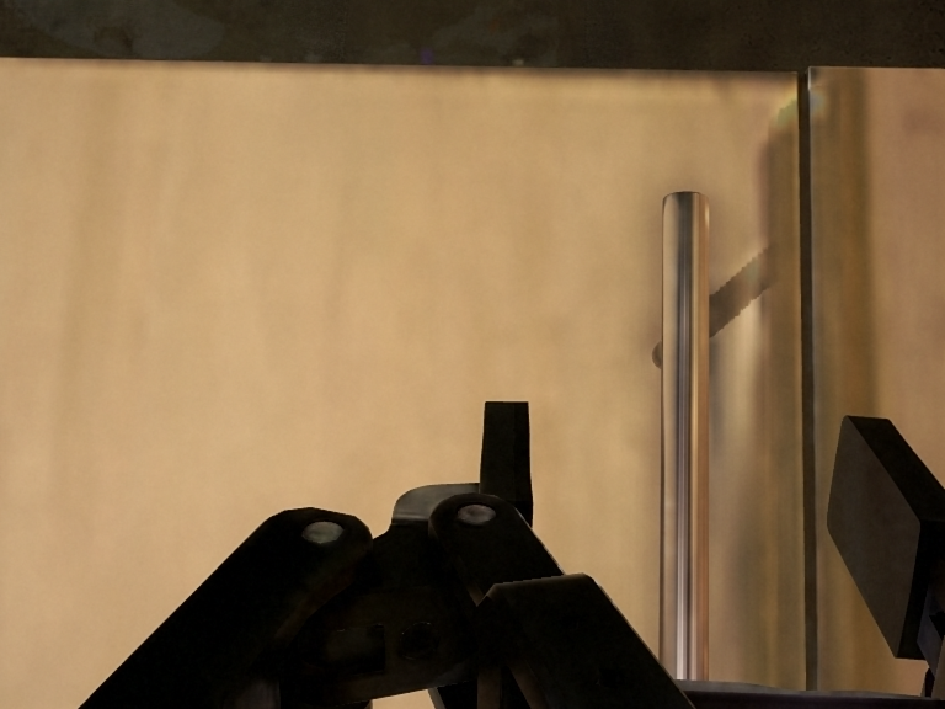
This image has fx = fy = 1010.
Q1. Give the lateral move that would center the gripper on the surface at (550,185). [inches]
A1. 0.7 inches to the left

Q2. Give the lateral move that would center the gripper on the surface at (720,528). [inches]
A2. 1.2 inches to the right

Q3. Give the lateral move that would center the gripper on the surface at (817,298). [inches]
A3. 2.3 inches to the right

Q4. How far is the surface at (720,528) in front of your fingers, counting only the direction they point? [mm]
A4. about 92 millimeters

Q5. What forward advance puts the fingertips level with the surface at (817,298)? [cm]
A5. about 12.4 centimeters

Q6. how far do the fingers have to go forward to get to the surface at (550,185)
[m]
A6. about 0.140 meters

